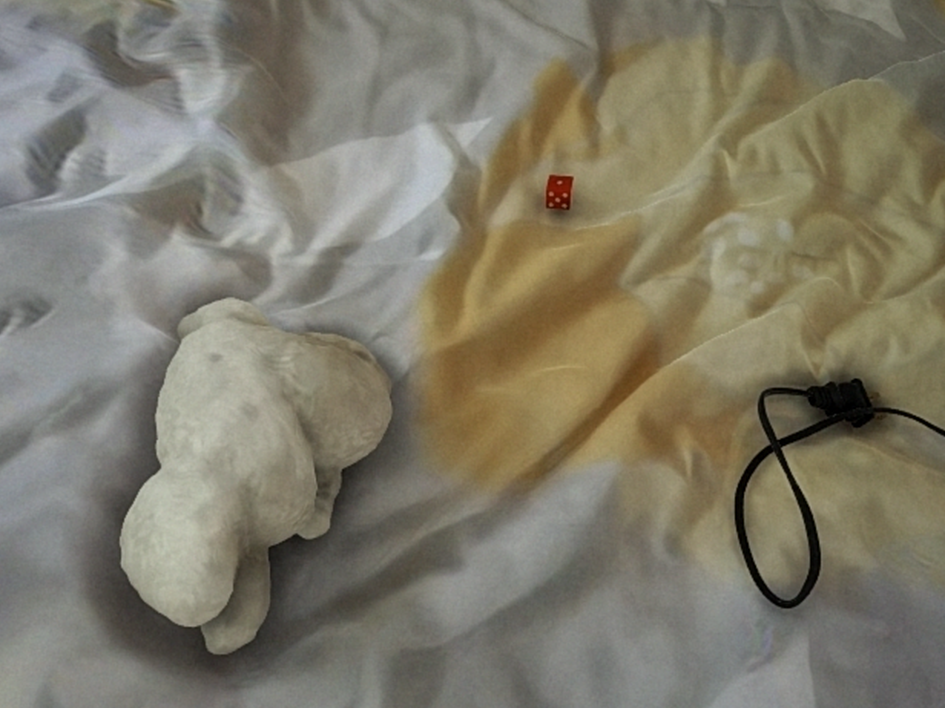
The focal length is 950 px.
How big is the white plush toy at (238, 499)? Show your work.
Physical size ≈ 14.2 cm
Opposite edges: (193, 626), (298, 334)
Size in pixels = sqrt((298 - 193)^2 + (626 - 334)^2) = 310 px
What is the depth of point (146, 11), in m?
0.630
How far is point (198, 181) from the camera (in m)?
0.554
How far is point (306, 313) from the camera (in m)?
0.509
